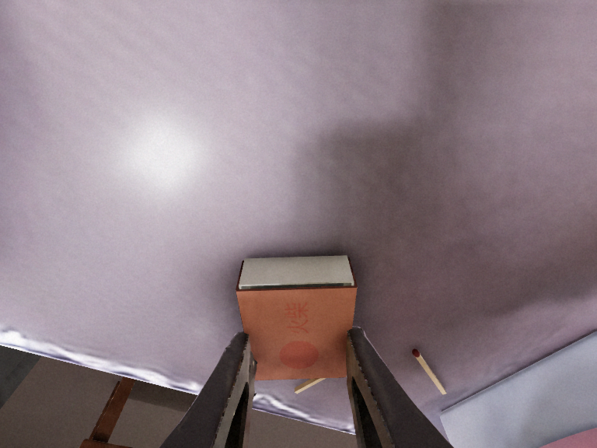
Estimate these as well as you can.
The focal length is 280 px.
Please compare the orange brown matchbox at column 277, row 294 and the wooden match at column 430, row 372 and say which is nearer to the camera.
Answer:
the orange brown matchbox
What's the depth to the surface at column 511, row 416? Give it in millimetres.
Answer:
~127 millimetres
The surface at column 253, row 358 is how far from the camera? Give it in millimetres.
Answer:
~96 millimetres
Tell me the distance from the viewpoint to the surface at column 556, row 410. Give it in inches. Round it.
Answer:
~5 inches
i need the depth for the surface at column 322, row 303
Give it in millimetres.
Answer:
~84 millimetres
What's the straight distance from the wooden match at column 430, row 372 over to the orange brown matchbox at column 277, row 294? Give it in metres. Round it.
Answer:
~0.09 metres
